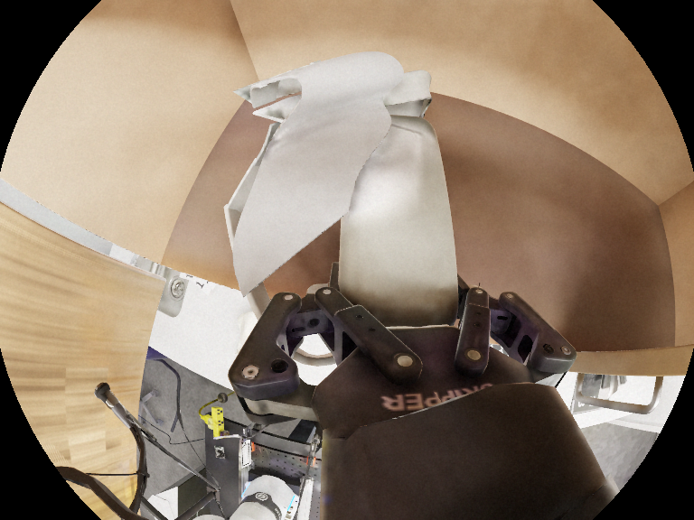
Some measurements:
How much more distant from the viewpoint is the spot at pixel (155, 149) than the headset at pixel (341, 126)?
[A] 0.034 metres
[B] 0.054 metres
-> B
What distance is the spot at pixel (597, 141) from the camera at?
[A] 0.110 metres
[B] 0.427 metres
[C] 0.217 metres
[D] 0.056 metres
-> C
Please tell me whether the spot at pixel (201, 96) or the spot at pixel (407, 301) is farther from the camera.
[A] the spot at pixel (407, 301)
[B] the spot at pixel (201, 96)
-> B
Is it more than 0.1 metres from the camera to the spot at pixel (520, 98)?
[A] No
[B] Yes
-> B
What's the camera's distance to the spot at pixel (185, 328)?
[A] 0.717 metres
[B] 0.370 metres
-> A
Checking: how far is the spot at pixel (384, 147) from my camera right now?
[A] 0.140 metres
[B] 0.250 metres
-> A
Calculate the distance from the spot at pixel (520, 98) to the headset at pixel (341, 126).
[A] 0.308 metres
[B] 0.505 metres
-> A
